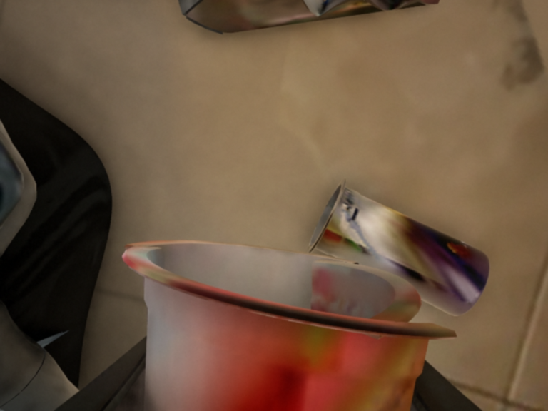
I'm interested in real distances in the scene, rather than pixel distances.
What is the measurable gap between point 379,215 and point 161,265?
15.6 cm

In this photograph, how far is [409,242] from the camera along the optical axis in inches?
8.71

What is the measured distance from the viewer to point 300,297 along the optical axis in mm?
104

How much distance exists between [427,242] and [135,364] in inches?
6.85

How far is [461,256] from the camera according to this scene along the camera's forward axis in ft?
0.730

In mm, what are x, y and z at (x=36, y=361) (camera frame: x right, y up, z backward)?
(-88, -58, -168)

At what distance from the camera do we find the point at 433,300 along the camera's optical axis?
0.228m

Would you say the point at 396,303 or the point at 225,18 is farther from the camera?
the point at 225,18

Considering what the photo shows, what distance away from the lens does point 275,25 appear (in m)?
0.262

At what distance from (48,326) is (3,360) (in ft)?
0.305

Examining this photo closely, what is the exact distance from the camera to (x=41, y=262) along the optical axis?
0.216 m

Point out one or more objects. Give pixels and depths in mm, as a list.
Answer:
- cup [453,261]: 221 mm

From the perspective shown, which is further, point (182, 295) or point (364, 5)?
point (364, 5)

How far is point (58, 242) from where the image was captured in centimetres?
22.4

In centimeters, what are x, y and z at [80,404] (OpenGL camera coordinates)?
(-2.9, -2.9, -6.7)

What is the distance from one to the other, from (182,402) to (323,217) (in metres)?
0.199

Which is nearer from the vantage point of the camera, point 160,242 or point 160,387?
point 160,387

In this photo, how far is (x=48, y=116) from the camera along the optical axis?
0.852 ft
